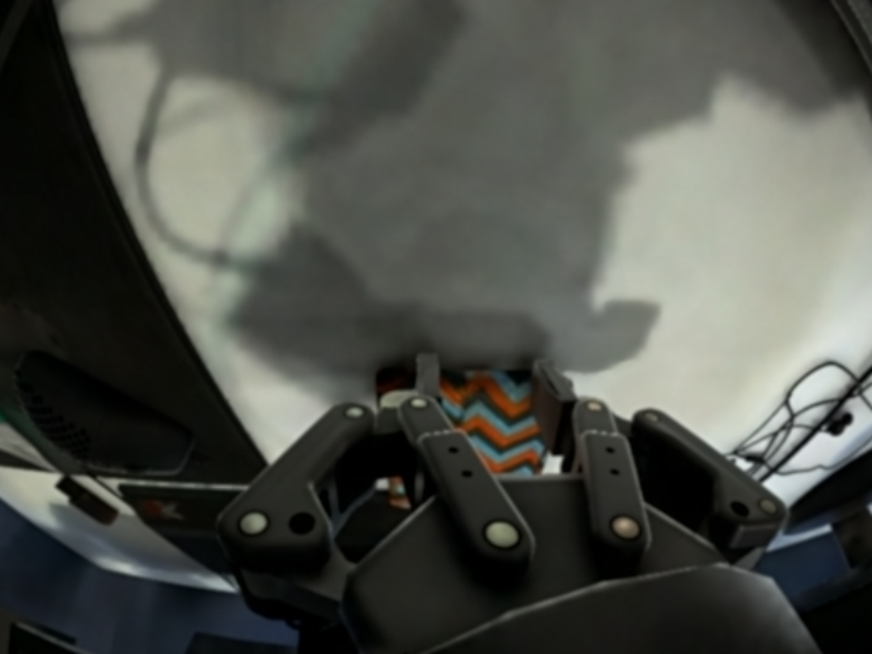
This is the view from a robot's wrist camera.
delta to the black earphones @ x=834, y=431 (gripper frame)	25.9 centimetres right, 4.9 centimetres down, 0.7 centimetres forward
